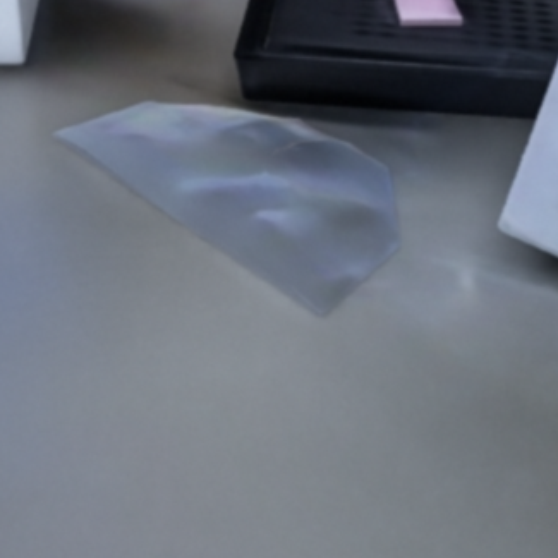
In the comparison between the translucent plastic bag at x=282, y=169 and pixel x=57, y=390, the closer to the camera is pixel x=57, y=390.
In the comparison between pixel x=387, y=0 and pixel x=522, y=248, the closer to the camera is pixel x=522, y=248.
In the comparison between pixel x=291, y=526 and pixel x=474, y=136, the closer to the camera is pixel x=291, y=526.
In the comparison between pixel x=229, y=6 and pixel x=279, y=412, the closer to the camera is pixel x=279, y=412.
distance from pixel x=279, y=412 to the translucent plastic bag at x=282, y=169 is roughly 120 mm
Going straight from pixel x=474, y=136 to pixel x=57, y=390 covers 213 mm.
